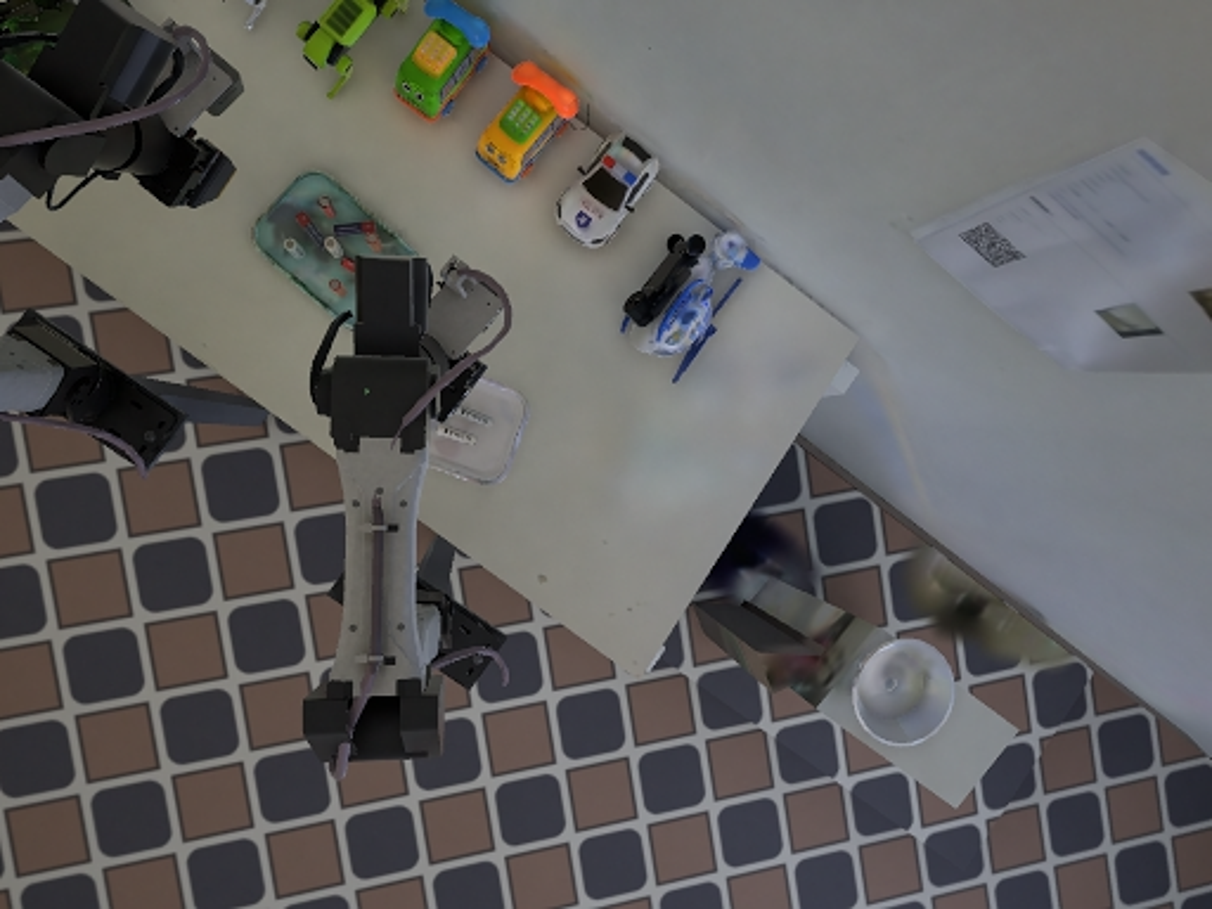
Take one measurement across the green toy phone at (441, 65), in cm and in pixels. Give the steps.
Physical size ≈ 13.3 cm
Edges: (421, 117), (465, 9)
Size in pixels = √((465 - 421)² + (117 - 9)²) = 117 px
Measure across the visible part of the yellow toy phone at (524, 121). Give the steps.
Physical size ≈ 13.0 cm
Edges: (490, 169), (554, 80)
Size in pixels = √((554 - 490)² + (169 - 80)²) = 110 px
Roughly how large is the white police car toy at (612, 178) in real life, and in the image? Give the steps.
Physical size ≈ 13.7 cm
Edges: (572, 236), (639, 142)
Size in pixels = √((639 - 572)² + (236 - 142)²) = 115 px
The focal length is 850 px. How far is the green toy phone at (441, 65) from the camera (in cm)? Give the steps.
Depth = focal length · physical size / size in pixels = 850 · 13.3 / 117 = 96.6 cm
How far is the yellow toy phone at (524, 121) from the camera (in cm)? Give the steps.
Depth = focal length · physical size / size in pixels = 850 · 13.0 / 110 = 100.5 cm
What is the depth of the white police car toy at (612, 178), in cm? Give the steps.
Depth = focal length · physical size / size in pixels = 850 · 13.7 / 115 = 101.3 cm
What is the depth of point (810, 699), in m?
1.388
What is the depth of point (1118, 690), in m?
2.026
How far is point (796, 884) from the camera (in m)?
1.916
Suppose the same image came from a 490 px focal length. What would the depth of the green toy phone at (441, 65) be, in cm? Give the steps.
Depth = focal length · physical size / size in pixels = 490 · 13.3 / 117 = 55.7 cm
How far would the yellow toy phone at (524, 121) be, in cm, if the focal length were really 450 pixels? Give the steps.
Depth = focal length · physical size / size in pixels = 450 · 13.0 / 110 = 53.2 cm
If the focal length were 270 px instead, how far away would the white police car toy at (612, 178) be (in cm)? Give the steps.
Depth = focal length · physical size / size in pixels = 270 · 13.7 / 115 = 32.2 cm
